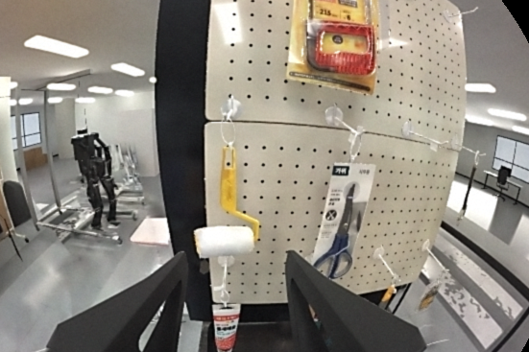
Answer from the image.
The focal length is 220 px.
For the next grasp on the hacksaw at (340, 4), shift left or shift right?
right
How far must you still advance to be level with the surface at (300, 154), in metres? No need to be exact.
0.26 metres
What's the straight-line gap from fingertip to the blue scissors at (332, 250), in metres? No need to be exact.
0.26 metres
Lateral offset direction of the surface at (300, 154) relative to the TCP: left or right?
right
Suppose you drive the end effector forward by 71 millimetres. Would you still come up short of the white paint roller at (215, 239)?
yes
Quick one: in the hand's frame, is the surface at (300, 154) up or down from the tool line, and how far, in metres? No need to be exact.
down by 0.02 metres
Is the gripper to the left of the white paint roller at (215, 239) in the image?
no
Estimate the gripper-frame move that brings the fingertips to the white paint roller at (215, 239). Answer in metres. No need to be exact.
left by 0.03 metres; down by 0.11 metres; forward by 0.15 metres
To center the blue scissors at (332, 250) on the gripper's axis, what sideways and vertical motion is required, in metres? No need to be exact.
right by 0.14 metres; down by 0.14 metres
